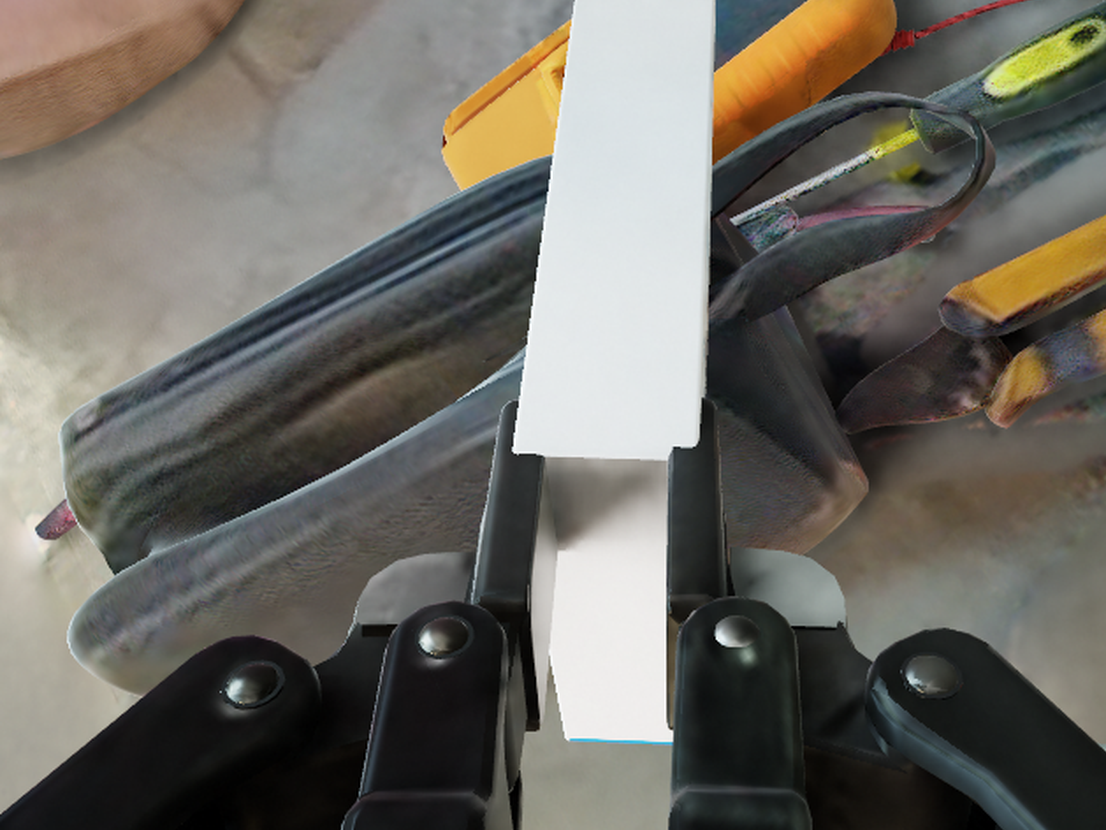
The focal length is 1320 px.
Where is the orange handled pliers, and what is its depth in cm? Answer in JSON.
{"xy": [973, 310], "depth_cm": 46.5}
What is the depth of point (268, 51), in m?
0.626
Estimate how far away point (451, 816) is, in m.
0.108
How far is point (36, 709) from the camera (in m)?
0.583
